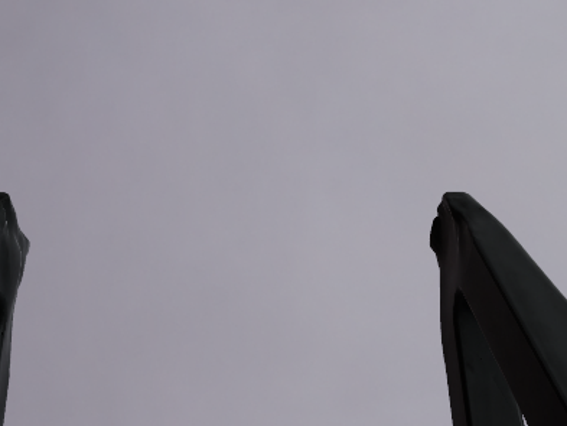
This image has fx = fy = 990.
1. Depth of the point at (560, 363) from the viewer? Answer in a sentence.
The camera is separated from the point at (560, 363) by 102 mm.
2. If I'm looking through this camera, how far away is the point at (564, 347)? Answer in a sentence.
Looking through the camera, the point at (564, 347) is about 105 mm away.
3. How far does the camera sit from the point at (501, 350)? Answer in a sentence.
The distance between the camera and the point at (501, 350) comes out to 117 mm.
